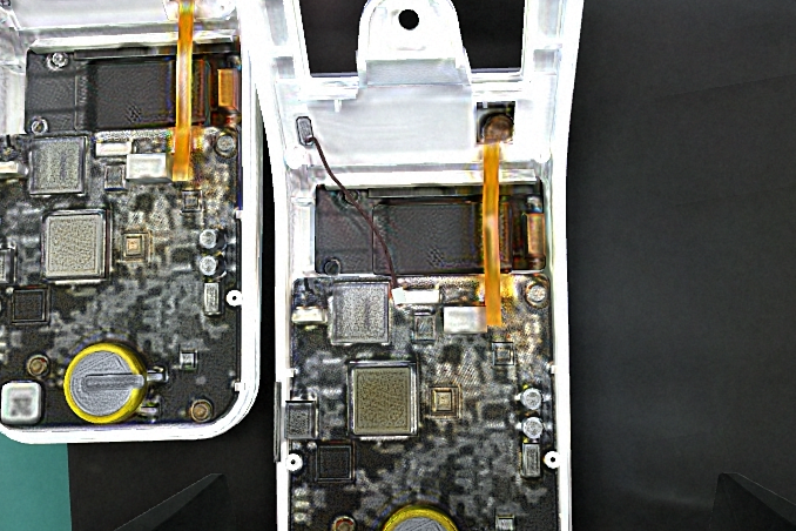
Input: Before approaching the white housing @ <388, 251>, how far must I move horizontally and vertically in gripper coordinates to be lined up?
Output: Left by 0.8 in, up by 1.1 in.
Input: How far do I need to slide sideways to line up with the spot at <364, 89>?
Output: Left by 1.0 in.
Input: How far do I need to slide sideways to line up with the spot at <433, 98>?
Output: Left by 0.4 in.
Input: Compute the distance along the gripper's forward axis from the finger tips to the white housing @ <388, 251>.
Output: 2.2 in.
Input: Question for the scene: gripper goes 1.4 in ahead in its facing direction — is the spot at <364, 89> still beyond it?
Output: Yes.
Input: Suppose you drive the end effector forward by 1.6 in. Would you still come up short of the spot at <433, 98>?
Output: Yes.
